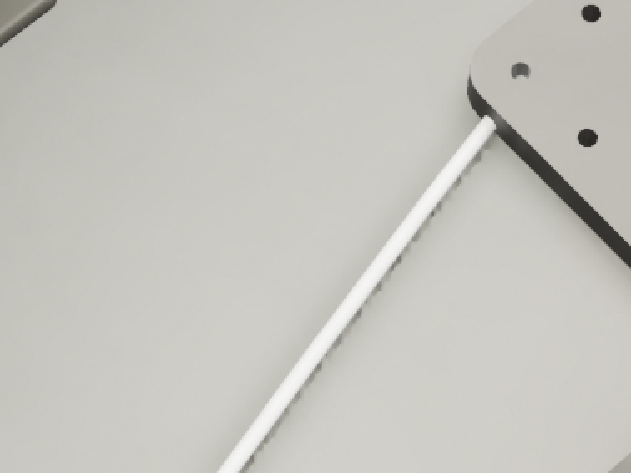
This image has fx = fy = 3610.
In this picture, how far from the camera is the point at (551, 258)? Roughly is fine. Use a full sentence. The point at (551, 258) has a depth from the camera of 94cm.
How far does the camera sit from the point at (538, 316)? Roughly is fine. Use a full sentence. From the lens, the point at (538, 316) is about 93cm away.
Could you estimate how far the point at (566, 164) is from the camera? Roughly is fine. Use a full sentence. The point at (566, 164) lies at roughly 93cm from the camera.
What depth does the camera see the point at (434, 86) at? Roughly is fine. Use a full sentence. Relative to the camera, the point at (434, 86) sits at a depth of 96cm.
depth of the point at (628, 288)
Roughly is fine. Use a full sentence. The camera sees the point at (628, 288) at a depth of 93cm.
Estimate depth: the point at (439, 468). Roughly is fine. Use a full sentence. The z-distance from the camera to the point at (439, 468) is 91cm.
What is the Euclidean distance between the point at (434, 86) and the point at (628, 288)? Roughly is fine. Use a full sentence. The segment joining the point at (434, 86) and the point at (628, 288) has a length of 8cm.
